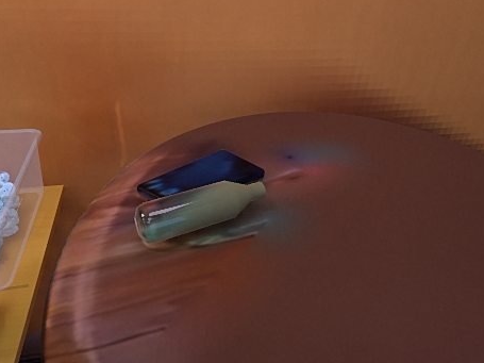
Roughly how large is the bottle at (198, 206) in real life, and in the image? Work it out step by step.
True size ≈ 17.1 cm
Endpoints: (136, 227), (263, 186)
Size in pixels = √((263 - 136)² + (227 - 186)²) = 133 px
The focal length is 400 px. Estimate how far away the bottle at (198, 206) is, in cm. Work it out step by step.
Depth = focal length · true size / size in pixels = 400 · 17.1 / 133 = 51.4 cm
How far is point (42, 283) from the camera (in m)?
1.061
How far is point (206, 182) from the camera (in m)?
0.573
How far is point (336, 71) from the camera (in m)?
0.910
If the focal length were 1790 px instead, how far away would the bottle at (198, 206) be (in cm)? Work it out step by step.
Depth = focal length · true size / size in pixels = 1790 · 17.1 / 133 = 230.1 cm
